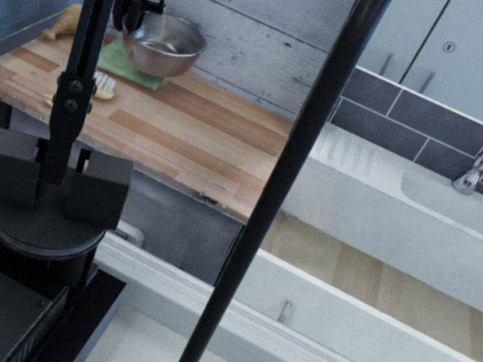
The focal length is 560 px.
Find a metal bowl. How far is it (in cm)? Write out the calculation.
Position in the image: (160, 43)
Endpoints: (122, 43), (207, 43)
Size in the image = 207 - 122 = 85 px
True size ≈ 11.4 cm
Distance = focal length * true size / size in the image = 560 * 11.4 / 85 = 75.1 cm
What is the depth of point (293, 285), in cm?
70.1
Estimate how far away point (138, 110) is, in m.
0.73
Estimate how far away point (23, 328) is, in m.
0.39
